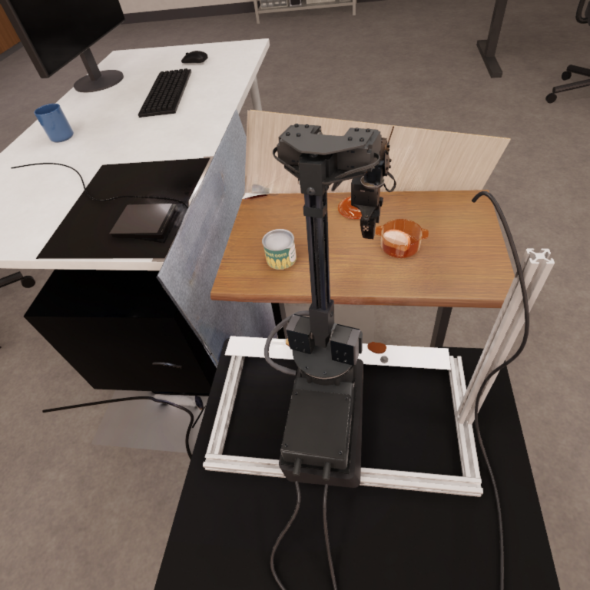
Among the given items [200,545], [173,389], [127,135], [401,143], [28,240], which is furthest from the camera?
[173,389]

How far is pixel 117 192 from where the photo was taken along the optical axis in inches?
43.49

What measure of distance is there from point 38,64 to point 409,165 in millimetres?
1266

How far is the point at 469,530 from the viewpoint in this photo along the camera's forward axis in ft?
1.819

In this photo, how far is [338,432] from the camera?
56.1cm

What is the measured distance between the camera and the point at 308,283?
0.831 m

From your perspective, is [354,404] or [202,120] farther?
[202,120]

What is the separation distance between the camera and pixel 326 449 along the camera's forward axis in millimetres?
548

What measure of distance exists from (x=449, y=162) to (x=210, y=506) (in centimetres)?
83.7

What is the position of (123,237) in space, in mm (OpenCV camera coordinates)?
(-403, -134, 962)

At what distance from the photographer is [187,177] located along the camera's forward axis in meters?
1.117

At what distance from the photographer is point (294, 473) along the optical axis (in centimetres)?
54.3

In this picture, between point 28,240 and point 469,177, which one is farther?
point 28,240

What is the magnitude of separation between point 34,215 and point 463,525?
1.176 m

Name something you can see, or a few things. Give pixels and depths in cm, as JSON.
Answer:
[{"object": "keyboard", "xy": [161, 101], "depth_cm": 143.2}, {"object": "blue mug", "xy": [58, 125], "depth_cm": 131.1}, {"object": "dark grey box", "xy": [132, 223], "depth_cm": 97.8}]

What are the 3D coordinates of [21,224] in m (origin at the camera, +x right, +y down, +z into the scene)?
(-0.705, -0.181, 1.058)

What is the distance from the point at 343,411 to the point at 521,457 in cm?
27.8

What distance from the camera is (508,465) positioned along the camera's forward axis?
23.71 inches
